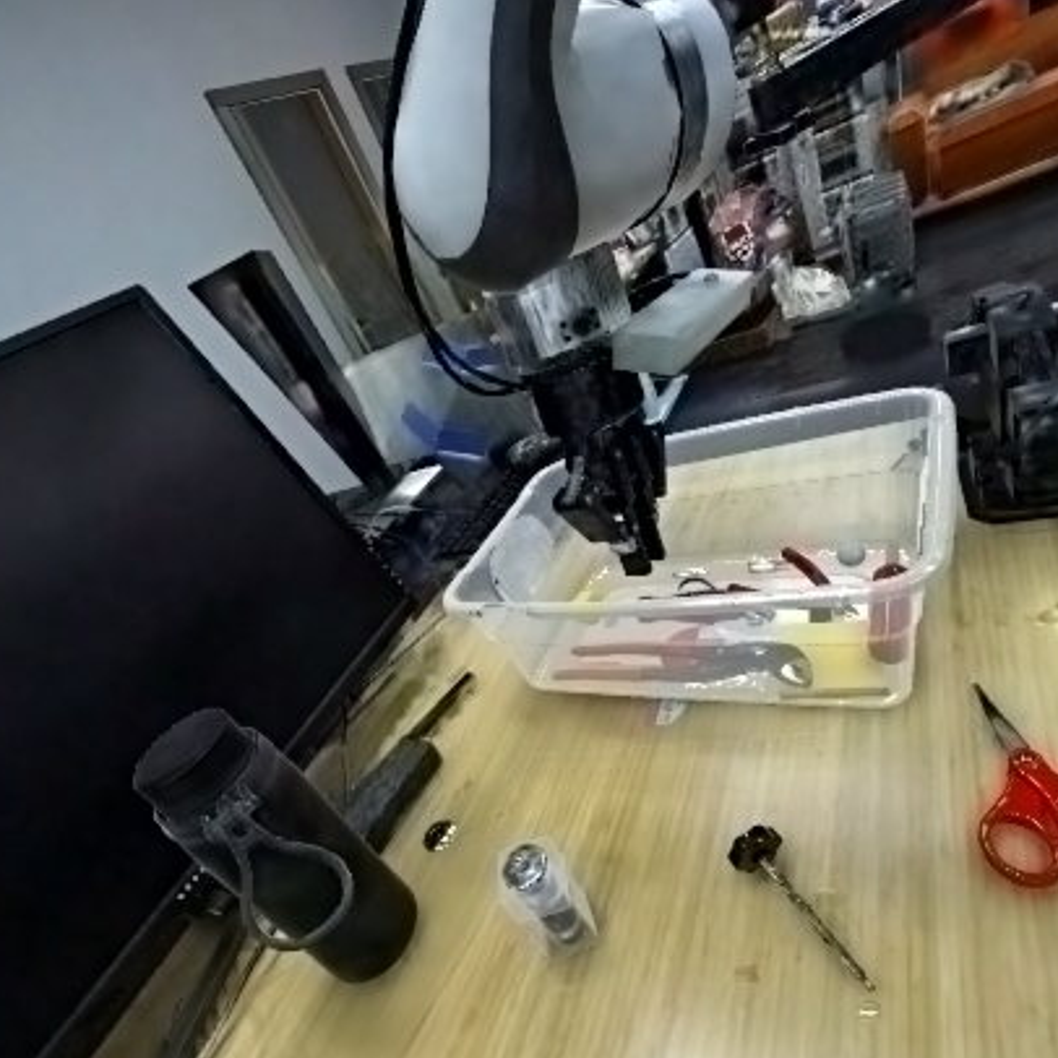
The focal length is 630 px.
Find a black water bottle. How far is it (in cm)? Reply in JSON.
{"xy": [251, 819], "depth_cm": 36.9}
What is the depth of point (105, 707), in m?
0.511
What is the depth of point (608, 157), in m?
0.264
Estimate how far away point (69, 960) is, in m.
0.459
